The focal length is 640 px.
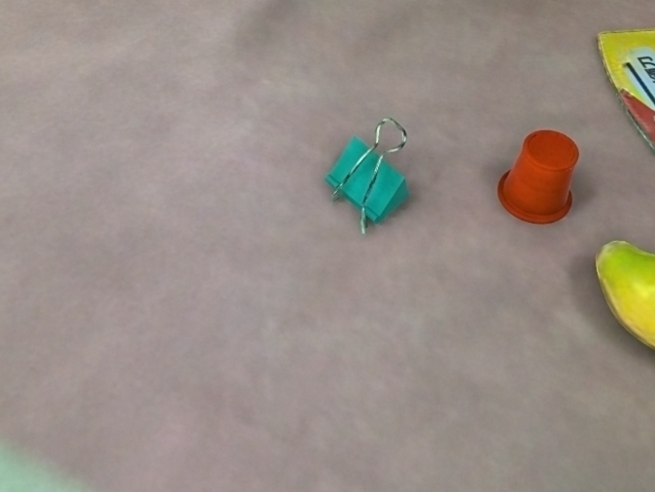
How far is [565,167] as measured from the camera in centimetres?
23.9

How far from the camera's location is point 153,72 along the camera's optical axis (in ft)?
1.043

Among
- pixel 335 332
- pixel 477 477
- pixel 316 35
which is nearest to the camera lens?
pixel 477 477

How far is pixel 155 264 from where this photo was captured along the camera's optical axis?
0.822 feet

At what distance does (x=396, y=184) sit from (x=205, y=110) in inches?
4.12

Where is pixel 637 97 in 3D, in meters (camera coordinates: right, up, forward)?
(0.150, 0.072, 0.301)

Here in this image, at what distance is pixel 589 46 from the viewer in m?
0.328

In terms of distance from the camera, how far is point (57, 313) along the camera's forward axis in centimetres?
23.9

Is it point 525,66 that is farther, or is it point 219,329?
point 525,66

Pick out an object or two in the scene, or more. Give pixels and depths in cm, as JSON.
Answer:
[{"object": "teal binder clip", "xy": [377, 180], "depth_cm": 26.0}, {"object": "small red cup", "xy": [544, 188], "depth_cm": 24.7}]

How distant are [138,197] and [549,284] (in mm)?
170

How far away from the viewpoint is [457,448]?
8.20 inches

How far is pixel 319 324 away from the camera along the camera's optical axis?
0.235m

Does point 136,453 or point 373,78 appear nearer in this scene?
point 136,453

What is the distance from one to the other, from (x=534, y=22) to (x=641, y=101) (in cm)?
7.7

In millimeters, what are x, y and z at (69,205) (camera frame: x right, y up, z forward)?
(-107, 17, 268)

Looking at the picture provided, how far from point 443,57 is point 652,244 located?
138 millimetres

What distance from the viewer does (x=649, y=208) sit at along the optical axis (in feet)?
0.866
